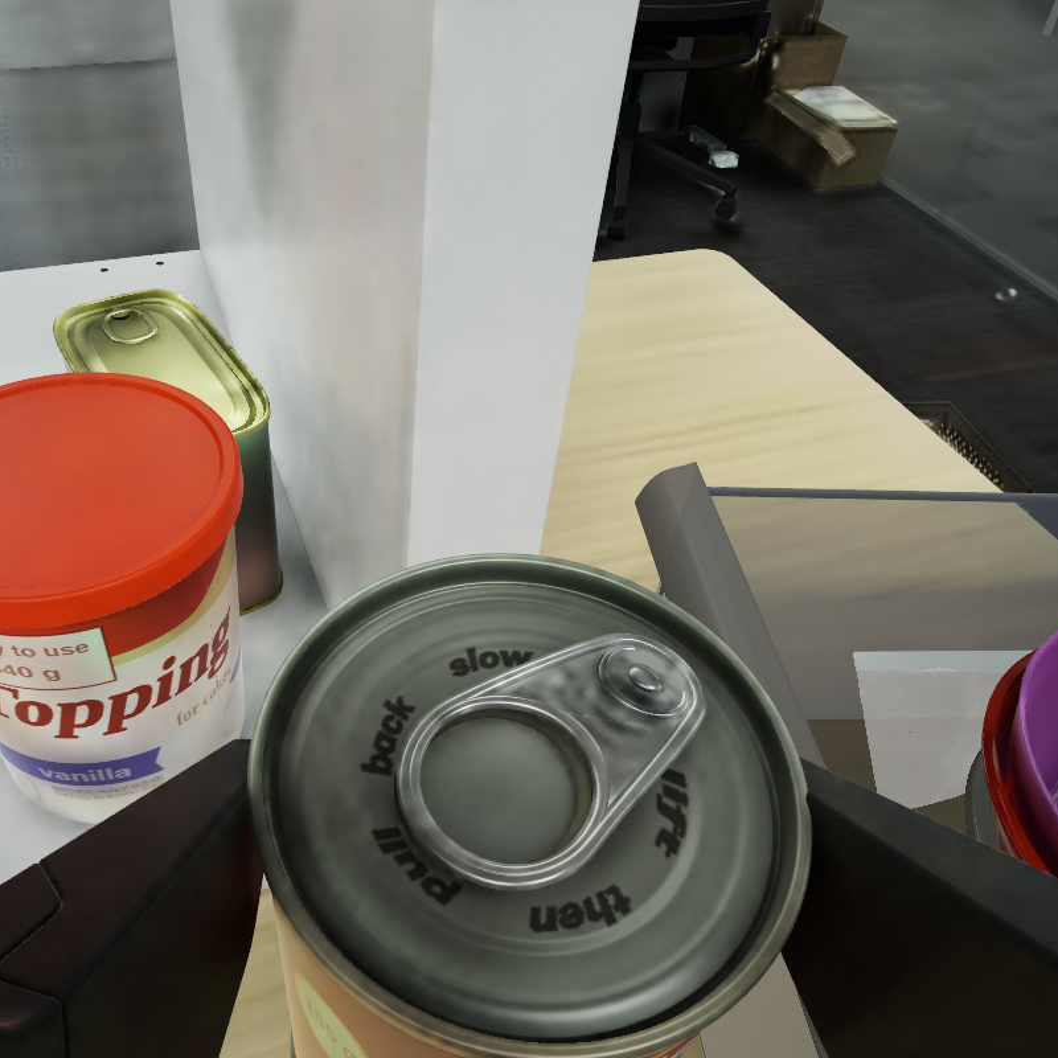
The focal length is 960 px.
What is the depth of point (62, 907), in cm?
6.5
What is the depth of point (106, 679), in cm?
24.8
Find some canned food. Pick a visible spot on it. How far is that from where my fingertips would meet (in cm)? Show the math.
Where the fingertips would meet: pixel (493, 790), depth ≈ 10.8 cm
Canned food: pixel (524, 868), depth ≈ 8.7 cm
Ahead = object depth − fingertip depth = 8.7 − 10.8 = -2.1 cm
Right of the fingertips ≈ 0.1 cm
Down from the fingertips ≈ 0.1 cm
Distance = √(ahead² + right² + down²) = √((-2.1)² + 0.1² + 0.1²) = 2.1 cm
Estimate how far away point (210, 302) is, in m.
0.535
